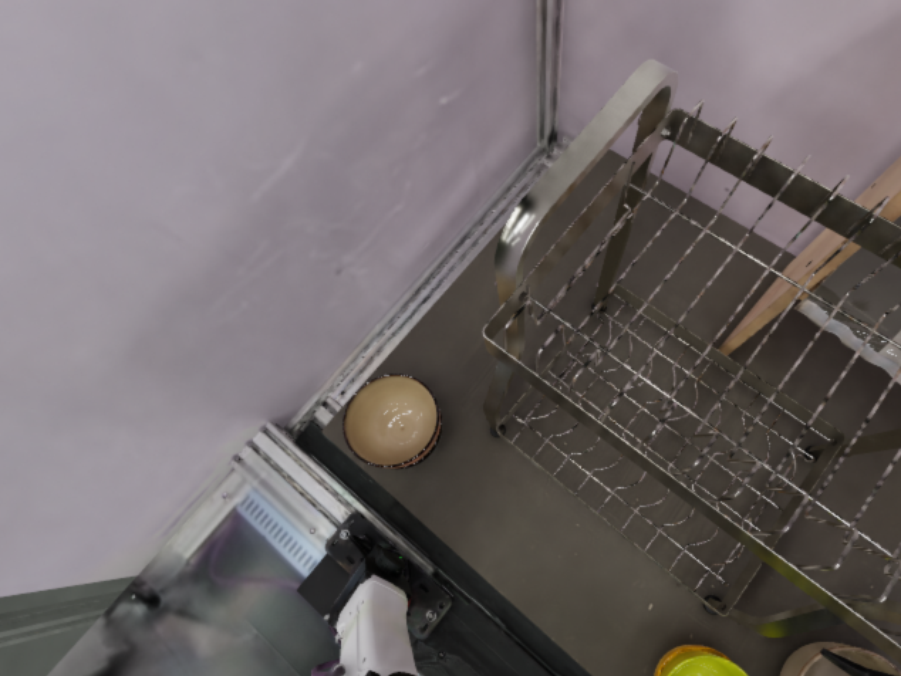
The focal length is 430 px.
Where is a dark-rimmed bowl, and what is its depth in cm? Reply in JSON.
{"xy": [384, 408], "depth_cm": 63.6}
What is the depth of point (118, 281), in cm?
39.9
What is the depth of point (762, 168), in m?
0.34
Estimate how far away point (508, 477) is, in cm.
65.0
